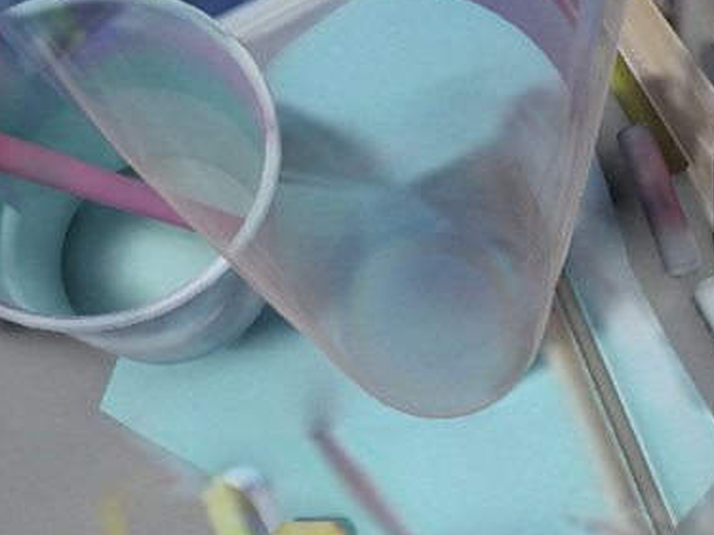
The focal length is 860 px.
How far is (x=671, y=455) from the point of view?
0.767 feet

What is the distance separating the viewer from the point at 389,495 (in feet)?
0.751

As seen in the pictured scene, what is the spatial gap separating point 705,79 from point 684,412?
10.0 cm

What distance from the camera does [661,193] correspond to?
24.0cm

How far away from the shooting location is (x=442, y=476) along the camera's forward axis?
23.1 centimetres

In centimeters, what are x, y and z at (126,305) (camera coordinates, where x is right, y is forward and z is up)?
(-6.3, 23.5, -1.0)

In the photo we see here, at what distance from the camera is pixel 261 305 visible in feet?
0.777

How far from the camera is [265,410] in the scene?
0.766 ft

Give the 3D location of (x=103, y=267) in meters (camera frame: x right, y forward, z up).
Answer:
(-0.071, 0.238, 0.001)

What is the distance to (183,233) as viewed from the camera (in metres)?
0.241

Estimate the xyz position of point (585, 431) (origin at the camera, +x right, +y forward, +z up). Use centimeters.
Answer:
(6.0, 23.5, -4.3)

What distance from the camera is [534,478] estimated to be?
231 mm

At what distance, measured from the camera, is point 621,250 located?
24.8cm

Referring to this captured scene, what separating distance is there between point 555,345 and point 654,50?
3.86 inches
